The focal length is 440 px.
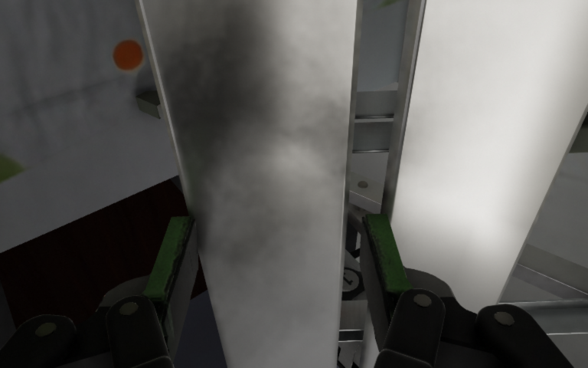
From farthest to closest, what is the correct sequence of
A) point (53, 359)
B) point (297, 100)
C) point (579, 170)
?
1. point (579, 170)
2. point (297, 100)
3. point (53, 359)

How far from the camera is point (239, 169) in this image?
0.451 ft

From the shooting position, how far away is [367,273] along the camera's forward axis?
5.64 inches

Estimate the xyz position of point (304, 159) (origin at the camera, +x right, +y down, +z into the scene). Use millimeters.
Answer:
(3, -8, 136)

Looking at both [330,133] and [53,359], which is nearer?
[53,359]

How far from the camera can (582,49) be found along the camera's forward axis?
114mm

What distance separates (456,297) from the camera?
18.4 cm

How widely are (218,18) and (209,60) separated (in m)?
0.01

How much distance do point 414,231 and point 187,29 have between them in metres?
0.10

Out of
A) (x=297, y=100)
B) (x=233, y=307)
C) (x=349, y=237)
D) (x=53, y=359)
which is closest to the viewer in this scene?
(x=53, y=359)

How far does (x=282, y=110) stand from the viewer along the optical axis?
12.4 centimetres

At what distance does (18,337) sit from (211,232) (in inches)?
2.58

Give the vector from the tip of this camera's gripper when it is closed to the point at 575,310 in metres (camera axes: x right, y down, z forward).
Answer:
(0.154, 0.049, 0.072)

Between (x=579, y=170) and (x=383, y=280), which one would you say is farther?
(x=579, y=170)

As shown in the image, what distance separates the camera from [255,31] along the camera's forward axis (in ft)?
0.36

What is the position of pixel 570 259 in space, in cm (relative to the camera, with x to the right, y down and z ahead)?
(36.6, 10.0, 58.6)

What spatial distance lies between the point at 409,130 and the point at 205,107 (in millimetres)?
59

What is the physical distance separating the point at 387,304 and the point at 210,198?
65 millimetres

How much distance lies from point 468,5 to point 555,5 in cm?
2.1

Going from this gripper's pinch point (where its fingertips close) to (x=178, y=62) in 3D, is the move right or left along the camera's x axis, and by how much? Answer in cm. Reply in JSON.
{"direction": "left", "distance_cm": 2.5}

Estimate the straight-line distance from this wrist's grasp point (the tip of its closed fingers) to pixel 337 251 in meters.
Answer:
0.02

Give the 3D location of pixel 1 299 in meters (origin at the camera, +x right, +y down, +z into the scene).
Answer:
(-0.553, 0.217, 0.833)

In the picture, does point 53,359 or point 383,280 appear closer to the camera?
point 53,359

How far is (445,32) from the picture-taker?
4.36 inches

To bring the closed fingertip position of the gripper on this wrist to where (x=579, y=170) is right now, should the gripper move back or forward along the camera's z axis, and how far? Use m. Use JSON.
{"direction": "forward", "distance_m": 0.362}

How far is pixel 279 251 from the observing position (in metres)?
0.16

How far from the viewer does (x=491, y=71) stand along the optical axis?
118 mm
